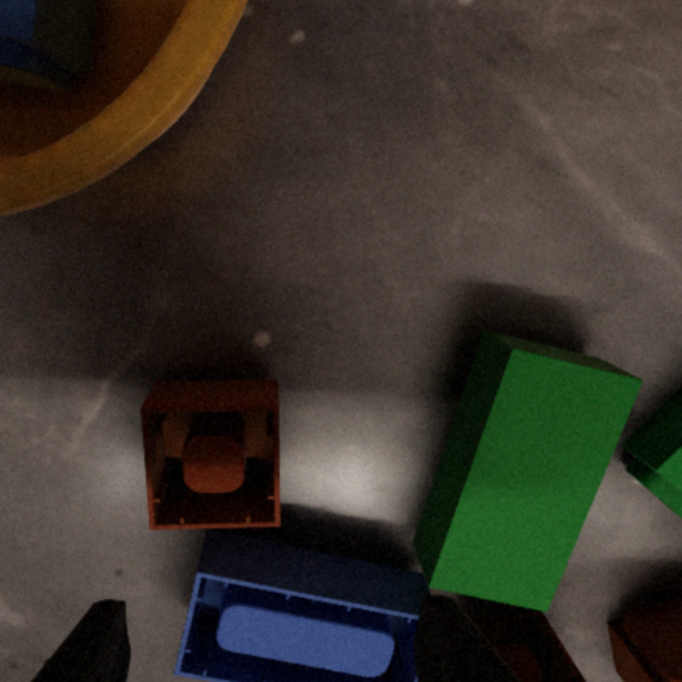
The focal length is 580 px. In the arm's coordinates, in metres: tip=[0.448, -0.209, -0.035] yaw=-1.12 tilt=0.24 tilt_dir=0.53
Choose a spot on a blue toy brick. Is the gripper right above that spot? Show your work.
Blue toy brick: pixel (357, 622)
Spot straight below the gripper: (277, 501)
Gap right in the picture ≈ 0.022 m
Gap up in the picture ≈ -0.037 m
Picture right, in the arm's axes = (cos(yaw), sin(yaw)) = (cos(-1.12), sin(-1.12)) = (0.436, -0.900)
Picture up, in the arm's axes = (-sin(yaw), cos(yaw)) = (0.900, 0.436)
Move = gap right × picture right + gap up × picture up = 0.022 × (0.436, -0.900) + (-0.037) × (0.900, 0.436) = (-0.024, -0.036) m
Goal = tip + move = (0.448, -0.209) + (-0.024, -0.036) = (0.424, -0.245) m
Distance to move = √((-0.024)² + (-0.036)²) = 0.043 m
Lined up (within 0.02 m)? 0.043 ≥ 0.02, so no
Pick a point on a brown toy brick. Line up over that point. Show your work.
Brown toy brick: pixel (226, 476)
Spot straight below the gripper: (277, 501)
Gap right in the picture ≈ -0.012 m
Gap up in the picture ≈ 0.006 m
Picture right, in the arm's axes = (cos(yaw), sin(yaw)) = (cos(-1.12), sin(-1.12)) = (0.436, -0.900)
Picture up, in the arm's axes = (-sin(yaw), cos(yaw)) = (0.900, 0.436)
Move = gap right × picture right + gap up × picture up = -0.012 × (0.436, -0.900) + 0.006 × (0.900, 0.436) = (0.000, 0.013) m
Goal = tip + move = (0.448, -0.209) + (0.000, 0.013) = (0.448, -0.196) m
Distance to move = √(0.000² + 0.013²) = 0.013 m
Lined up before the move (within 0.02 m)? 0.013 < 0.02, so yes
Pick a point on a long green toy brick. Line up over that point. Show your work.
Long green toy brick: pixel (523, 498)
Spot straight below the gripper: (277, 501)
Gap right in the picture ≈ 0.060 m
Gap up in the picture ≈ 0.002 m
Picture right, in the arm's axes = (cos(yaw), sin(yaw)) = (cos(-1.12), sin(-1.12)) = (0.436, -0.900)
Picture up, in the arm's axes = (-sin(yaw), cos(yaw)) = (0.900, 0.436)
Move = gap right × picture right + gap up × picture up = 0.060 × (0.436, -0.900) + 0.002 × (0.900, 0.436) = (0.028, -0.053) m
Goal = tip + move = (0.448, -0.209) + (0.028, -0.053) = (0.476, -0.262) m
Distance to move = √(0.028² + (-0.053)²) = 0.060 m
Lined up before the move (within 0.02 m)? 0.060 ≥ 0.02, so no
